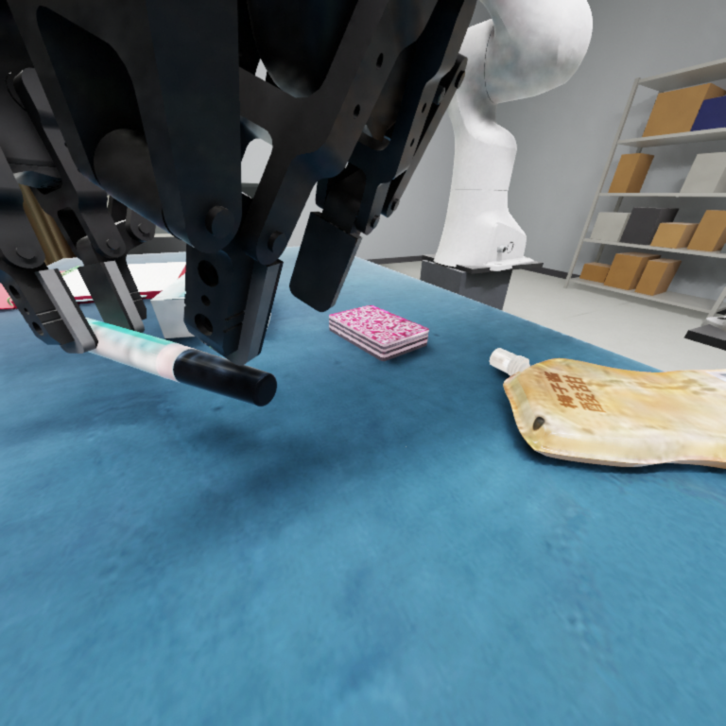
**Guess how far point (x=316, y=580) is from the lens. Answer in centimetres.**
11.2

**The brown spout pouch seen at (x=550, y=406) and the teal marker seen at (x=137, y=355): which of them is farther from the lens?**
brown spout pouch

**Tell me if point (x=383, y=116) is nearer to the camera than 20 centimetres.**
yes

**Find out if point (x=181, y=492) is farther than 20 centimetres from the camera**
no

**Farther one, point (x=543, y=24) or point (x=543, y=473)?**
point (x=543, y=24)

